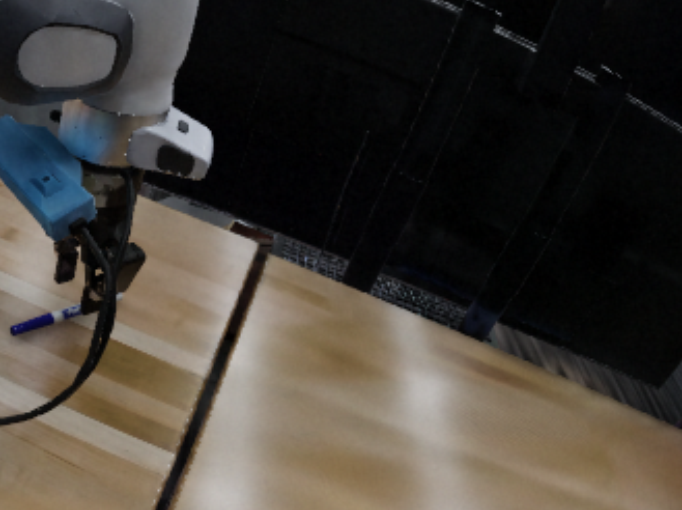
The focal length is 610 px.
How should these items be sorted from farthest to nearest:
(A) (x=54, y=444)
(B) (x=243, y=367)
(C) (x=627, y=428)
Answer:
(C) (x=627, y=428) > (B) (x=243, y=367) > (A) (x=54, y=444)

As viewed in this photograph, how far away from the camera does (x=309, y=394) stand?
25.25 inches

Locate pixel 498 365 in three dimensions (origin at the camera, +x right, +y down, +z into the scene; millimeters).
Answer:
(225, 152, 840)

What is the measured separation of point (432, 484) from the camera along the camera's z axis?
0.609 meters

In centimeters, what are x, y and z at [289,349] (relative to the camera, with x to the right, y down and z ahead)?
(-5.7, 10.6, 68.6)

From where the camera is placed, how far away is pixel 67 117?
0.437m

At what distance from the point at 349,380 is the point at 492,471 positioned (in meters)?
0.198

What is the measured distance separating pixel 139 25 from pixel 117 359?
12.86 inches

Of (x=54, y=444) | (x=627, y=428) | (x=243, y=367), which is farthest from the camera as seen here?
(x=627, y=428)

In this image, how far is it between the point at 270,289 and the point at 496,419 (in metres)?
0.330

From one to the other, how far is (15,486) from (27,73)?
315 millimetres

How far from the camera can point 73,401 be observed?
1.643 ft

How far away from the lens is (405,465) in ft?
2.019

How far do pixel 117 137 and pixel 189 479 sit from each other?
0.293 metres

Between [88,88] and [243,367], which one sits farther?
[243,367]

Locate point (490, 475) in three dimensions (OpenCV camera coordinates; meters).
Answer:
(0.177, 0.244, 0.655)

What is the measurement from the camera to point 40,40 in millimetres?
332

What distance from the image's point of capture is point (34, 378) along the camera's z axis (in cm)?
49.9

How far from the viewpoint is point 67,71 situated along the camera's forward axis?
358 mm

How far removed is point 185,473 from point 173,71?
0.336m

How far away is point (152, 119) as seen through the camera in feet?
1.471

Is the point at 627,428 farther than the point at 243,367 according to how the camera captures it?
Yes

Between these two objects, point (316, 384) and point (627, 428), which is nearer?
point (316, 384)
